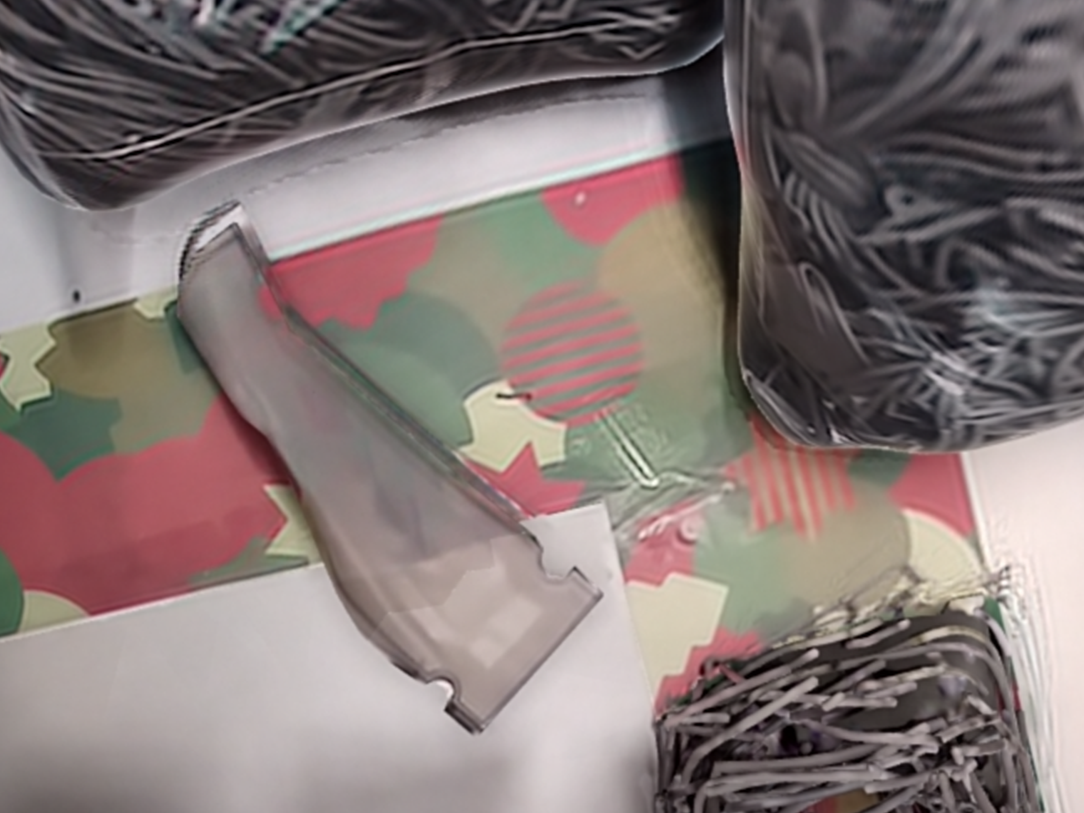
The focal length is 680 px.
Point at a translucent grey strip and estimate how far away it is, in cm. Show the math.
Location: (414, 569)
Opposite edges: (177, 306), (537, 670)
Size in pixels = √((537 − 177)² + (670 − 306)²) = 512 px
Actual size ≈ 13.9 cm
Depth = focal length × actual size / size in pixels = 680 × 13.9 / 512 = 18.5 cm
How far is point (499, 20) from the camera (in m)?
0.139
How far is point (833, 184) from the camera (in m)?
0.107
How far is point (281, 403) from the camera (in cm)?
18.4
